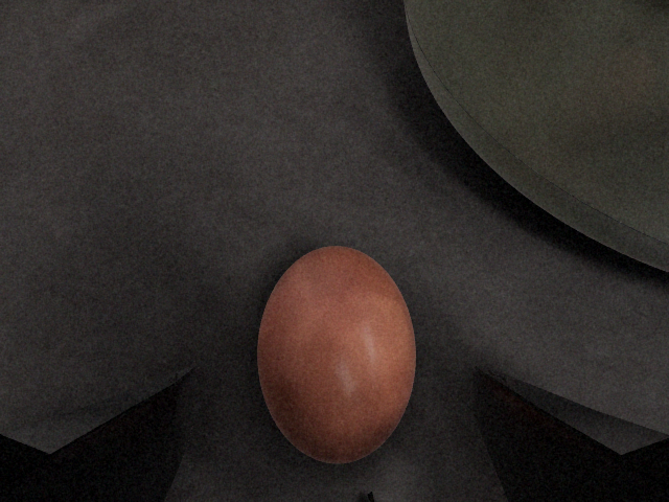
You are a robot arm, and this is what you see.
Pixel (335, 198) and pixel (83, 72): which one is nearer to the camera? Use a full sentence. In the depth comparison of pixel (335, 198) and pixel (83, 72), the closer one is pixel (335, 198).
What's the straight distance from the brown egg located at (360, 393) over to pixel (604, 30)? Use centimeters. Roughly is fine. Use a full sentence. As the crow flies, the brown egg located at (360, 393) to pixel (604, 30) is 10 cm.
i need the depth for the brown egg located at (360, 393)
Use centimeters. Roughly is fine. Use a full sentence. Looking through the camera, the brown egg located at (360, 393) is about 12 cm away.
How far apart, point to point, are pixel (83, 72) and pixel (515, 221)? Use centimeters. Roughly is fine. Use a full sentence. Pixel (515, 221) lies at a distance from pixel (83, 72) of about 19 cm.
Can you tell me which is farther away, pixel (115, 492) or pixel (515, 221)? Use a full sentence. For pixel (115, 492) versus pixel (515, 221), the deeper object is pixel (515, 221).
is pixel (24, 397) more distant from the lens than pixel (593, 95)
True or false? True
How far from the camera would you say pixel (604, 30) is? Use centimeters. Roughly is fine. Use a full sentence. Pixel (604, 30) has a depth from the camera of 11 cm.
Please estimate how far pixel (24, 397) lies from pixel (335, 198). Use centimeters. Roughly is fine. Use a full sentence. The distance from pixel (24, 397) to pixel (335, 198) is 12 cm.
